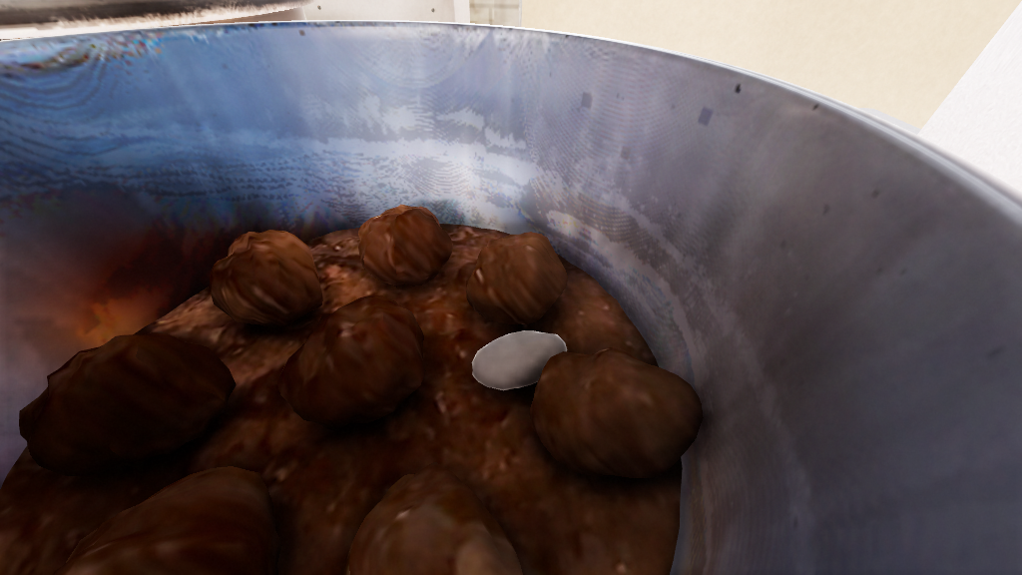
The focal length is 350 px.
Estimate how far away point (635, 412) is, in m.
0.064
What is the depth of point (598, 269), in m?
0.118
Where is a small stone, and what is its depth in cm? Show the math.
Position in the image: (516, 363)
Edges: (473, 371), (566, 347)
Apparent size = √((566 - 473)² + (371 - 347)²) = 96 px
True size ≈ 2.5 cm
Distance = focal length × true size / apparent size = 350 × 2.5 / 96 = 9.1 cm
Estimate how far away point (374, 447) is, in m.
0.078
